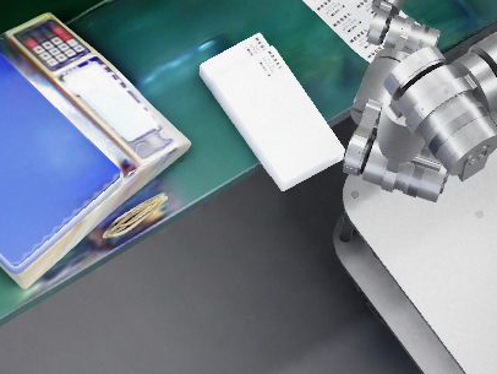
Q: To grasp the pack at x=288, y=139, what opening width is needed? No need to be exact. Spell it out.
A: Eleven centimetres
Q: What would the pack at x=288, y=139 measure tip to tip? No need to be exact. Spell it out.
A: Twenty centimetres
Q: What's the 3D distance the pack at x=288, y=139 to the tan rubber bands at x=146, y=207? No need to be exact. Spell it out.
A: Twenty-three centimetres
